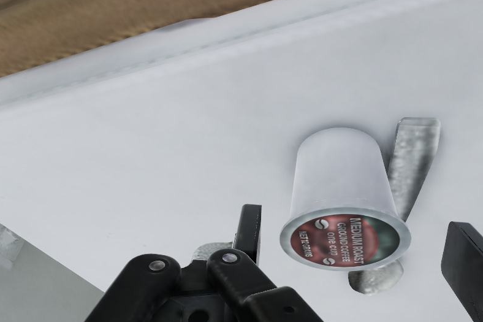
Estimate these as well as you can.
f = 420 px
Left or right of the gripper: the silver spoon at column 417, row 165? Answer: Right.
Tell me the sideways distance I'd have to cover to line up with the surface at column 283, row 180. Use cm. Answer: Left: 2.5 cm.
How much approach distance remains between the fingertips and the silver spoon at column 417, row 165 (cm)? Answer: Around 2.3 cm.
Is the surface at column 297, row 67 to your left, gripper-wise? Yes or no? Answer: Yes.
Give the two-axis move, ignoring depth, that centers the gripper on the surface at column 222, row 233. Use cm. Answer: Left: 6.1 cm, then down: 4.3 cm.
